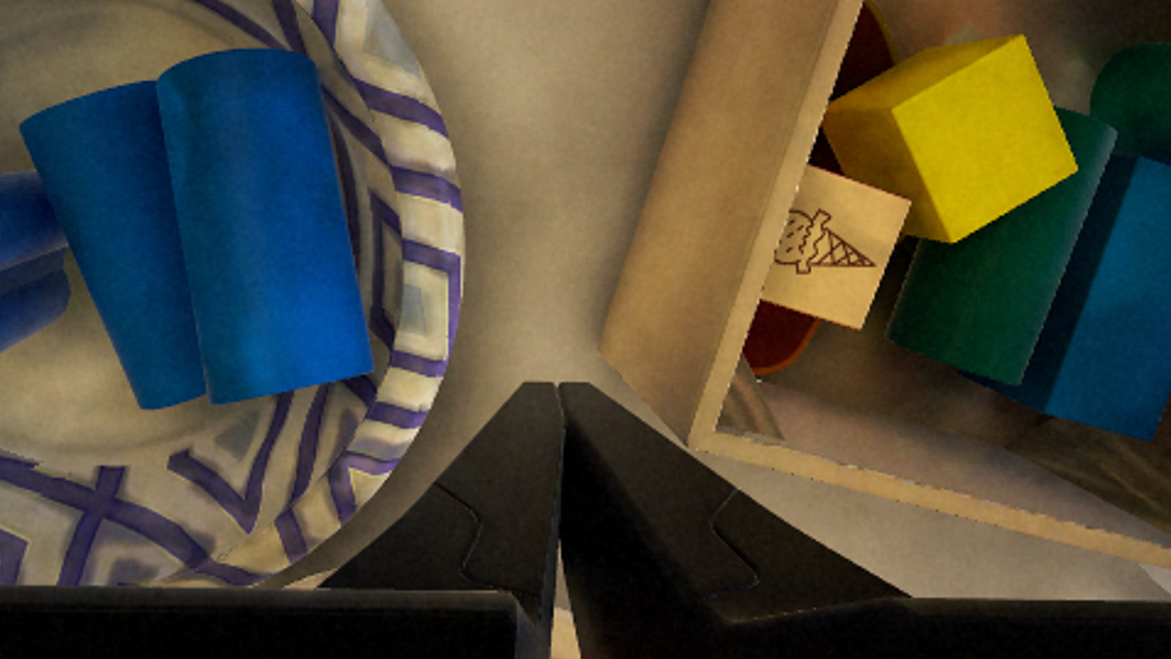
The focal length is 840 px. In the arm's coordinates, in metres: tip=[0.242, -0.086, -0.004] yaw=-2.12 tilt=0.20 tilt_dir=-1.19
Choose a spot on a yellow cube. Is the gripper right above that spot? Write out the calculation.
Yellow cube: pixel (1005, 131)
Going straight down, the gripper lands at: (477, 282)
Gap right in the picture ≈ 0.094 m
Gap up in the picture ≈ 0.038 m
Picture right, in the arm's axes = (cos(yaw), sin(yaw)) = (cos(-2.12), sin(-2.12)) = (-0.522, -0.853)
Picture up, in the arm's axes = (-sin(yaw), cos(yaw)) = (0.853, -0.522)
Move = gap right × picture right + gap up × picture up = 0.094 × (-0.522, -0.853) + 0.038 × (0.853, -0.522) = (-0.017, -0.100) m
Target = tip + move = (0.242, -0.086) + (-0.017, -0.100) = (0.225, -0.186) m
Length of the move = √((-0.017)² + (-0.100)²) = 0.101 m
Lined up (within 0.02 m)? 0.101 ≥ 0.02, so no
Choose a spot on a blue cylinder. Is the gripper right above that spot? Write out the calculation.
Blue cylinder: pixel (258, 278)
Going straight down, the gripper lands at: (477, 282)
Gap right in the picture ≈ -0.042 m
Gap up in the picture ≈ 0.011 m
Picture right, in the arm's axes = (cos(yaw), sin(yaw)) = (cos(-2.12), sin(-2.12)) = (-0.522, -0.853)
Picture up, in the arm's axes = (-sin(yaw), cos(yaw)) = (0.853, -0.522)
Move = gap right × picture right + gap up × picture up = -0.042 × (-0.522, -0.853) + 0.011 × (0.853, -0.522) = (0.031, 0.030) m
Target = tip + move = (0.242, -0.086) + (0.031, 0.030) = (0.273, -0.056) m
Length of the move = √(0.031² + 0.030²) = 0.043 m
Lined up (within 0.02 m)? 0.043 ≥ 0.02, so no
